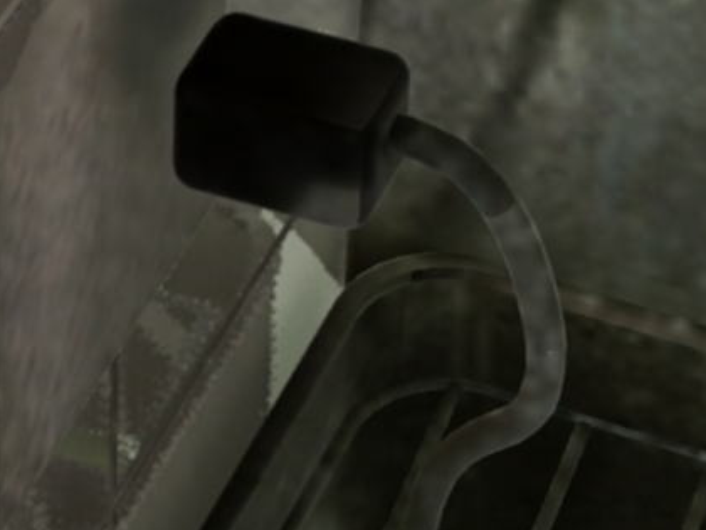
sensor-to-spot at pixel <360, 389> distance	97.4 centimetres
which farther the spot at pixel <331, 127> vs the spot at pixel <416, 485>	The spot at pixel <416, 485>
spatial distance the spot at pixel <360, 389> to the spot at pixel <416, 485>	10.4 centimetres
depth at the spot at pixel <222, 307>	89.6 centimetres
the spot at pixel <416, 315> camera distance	97.0 centimetres
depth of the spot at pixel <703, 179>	92.7 centimetres
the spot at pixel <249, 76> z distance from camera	76.2 centimetres
